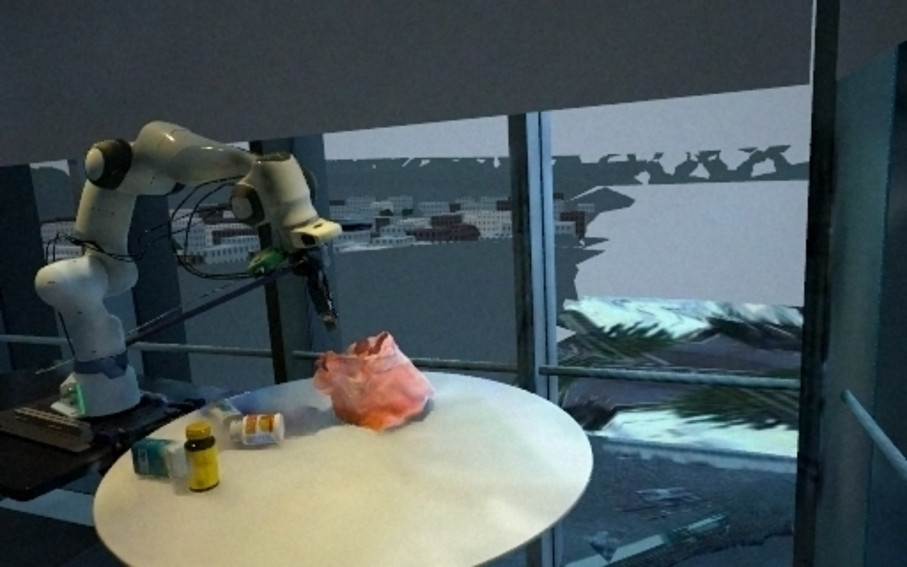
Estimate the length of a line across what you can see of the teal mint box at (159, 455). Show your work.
True size ≈ 6.3 cm
Endpoints: (158, 476), (161, 439)
Size in the image = √((161 - 158)² + (476 - 439)²) = 37 px
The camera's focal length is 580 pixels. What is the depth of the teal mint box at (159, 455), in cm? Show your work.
Depth = focal length · true size / size in the image = 580 · 6.3 / 37 = 98.8 cm
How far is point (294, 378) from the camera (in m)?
2.367
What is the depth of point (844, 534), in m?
1.760
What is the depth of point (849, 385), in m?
1.678
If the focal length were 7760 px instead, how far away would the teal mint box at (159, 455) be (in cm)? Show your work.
Depth = focal length · true size / size in the image = 7760 · 6.3 / 37 = 1321.3 cm
